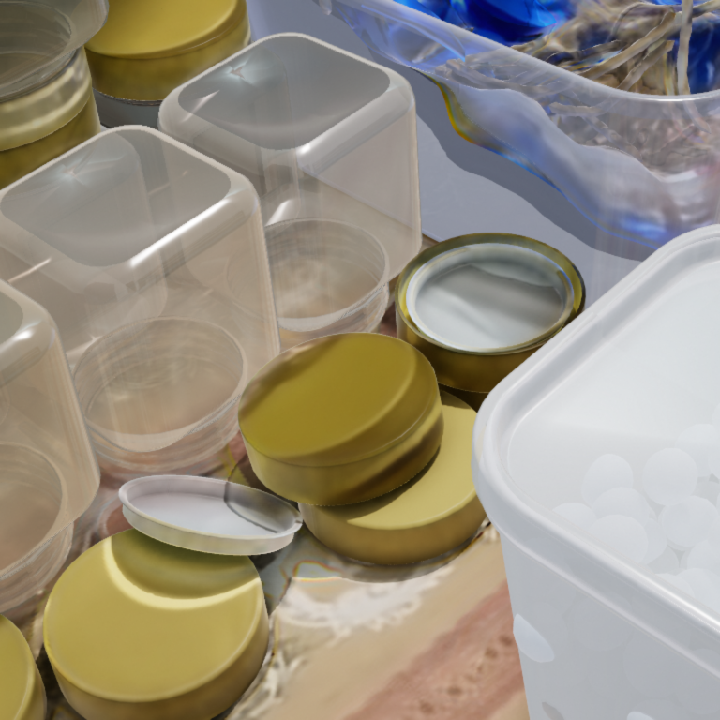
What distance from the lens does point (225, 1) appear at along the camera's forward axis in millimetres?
438

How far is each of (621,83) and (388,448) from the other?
0.155 metres

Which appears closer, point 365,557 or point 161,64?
point 365,557

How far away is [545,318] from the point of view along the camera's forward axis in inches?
16.08

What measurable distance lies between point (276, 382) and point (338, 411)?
0.025 metres

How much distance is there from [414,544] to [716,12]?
225mm

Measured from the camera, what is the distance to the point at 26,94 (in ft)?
1.230

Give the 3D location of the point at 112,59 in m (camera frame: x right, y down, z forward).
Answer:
(-0.076, -0.092, 0.419)

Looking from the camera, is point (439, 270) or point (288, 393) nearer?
point (288, 393)

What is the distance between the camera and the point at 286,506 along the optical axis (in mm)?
383

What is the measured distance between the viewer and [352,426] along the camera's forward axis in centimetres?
37.2

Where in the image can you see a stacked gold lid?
(377, 434)

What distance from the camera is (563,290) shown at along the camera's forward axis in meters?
0.413

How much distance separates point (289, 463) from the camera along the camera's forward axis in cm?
36.6

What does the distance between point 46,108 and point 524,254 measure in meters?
0.150

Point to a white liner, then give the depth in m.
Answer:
(274,521), 0.383 m

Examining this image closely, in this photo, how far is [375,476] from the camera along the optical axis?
1.203 feet

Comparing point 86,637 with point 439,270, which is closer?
point 86,637

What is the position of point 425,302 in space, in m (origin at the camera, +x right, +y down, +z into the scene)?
(0.020, -0.018, 0.418)
